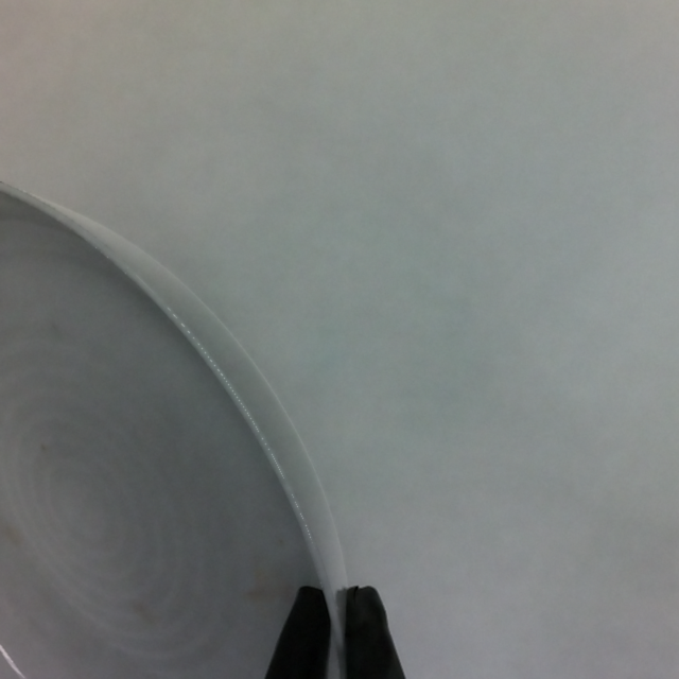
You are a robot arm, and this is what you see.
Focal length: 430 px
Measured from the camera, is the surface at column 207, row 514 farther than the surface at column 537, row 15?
no
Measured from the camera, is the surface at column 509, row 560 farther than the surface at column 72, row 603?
yes
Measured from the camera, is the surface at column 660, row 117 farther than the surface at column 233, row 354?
yes
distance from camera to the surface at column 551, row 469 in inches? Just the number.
7.5
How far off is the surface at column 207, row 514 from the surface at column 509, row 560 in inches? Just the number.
6.7
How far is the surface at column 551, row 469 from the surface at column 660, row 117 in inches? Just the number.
5.6
